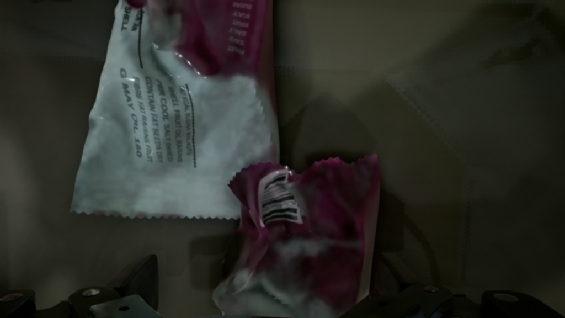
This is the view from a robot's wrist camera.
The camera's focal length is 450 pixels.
Left/right offset of the spot at (13, 288) with respect to the end effector? (in inches)
Left 4.2 inches
Quick one: gripper-relative move to the spot at (15, 244), all three components? (in inches)
Left 4.2 inches, up 0.4 inches, forward 0.2 inches
For alignment with the spot at (22, 250), what lateral step should the arm take? (in inches)
Left 4.1 inches
The spot at (13, 288): how far above or below the gripper axis, as the wrist camera sees it? (in inches)
Down 0.3 inches
In the tool frame, what's the up-or-down component of the offset to the spot at (22, 250) from the tool axis? (in inches)
Up 0.3 inches
